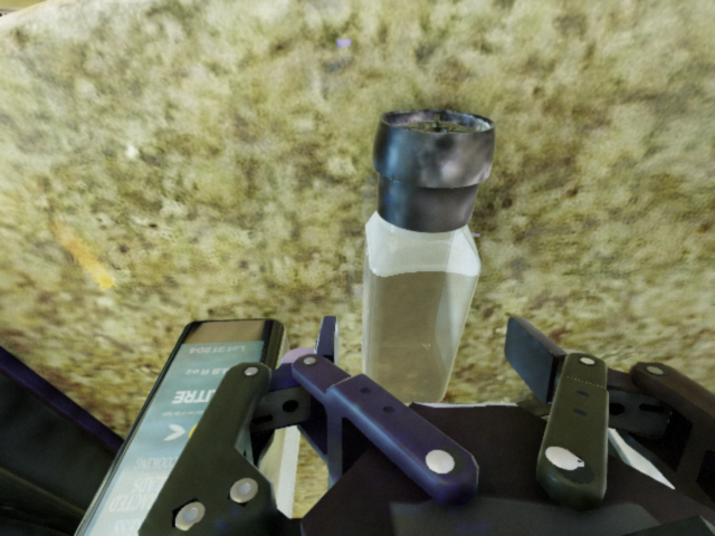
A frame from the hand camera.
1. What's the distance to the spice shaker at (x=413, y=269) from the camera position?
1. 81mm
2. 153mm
2. 153mm
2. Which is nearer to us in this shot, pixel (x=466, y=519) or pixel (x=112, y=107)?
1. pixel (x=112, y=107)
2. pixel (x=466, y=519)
2. pixel (x=466, y=519)
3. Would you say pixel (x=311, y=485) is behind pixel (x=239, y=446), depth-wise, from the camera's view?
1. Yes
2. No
1. Yes
